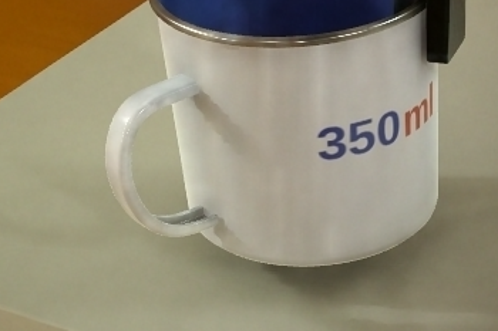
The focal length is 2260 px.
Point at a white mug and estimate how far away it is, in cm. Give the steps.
Pixel: (330, 115)
Edges: (133, 94), (437, 94)
Apparent span = 437 - 133 = 304 px
True span ~ 10.2 cm
Distance from the camera = focal length * true span / apparent span = 2260 * 10.2 / 304 = 75.8 cm
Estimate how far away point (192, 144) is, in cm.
75.4
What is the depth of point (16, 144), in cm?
87.9
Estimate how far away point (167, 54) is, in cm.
75.1
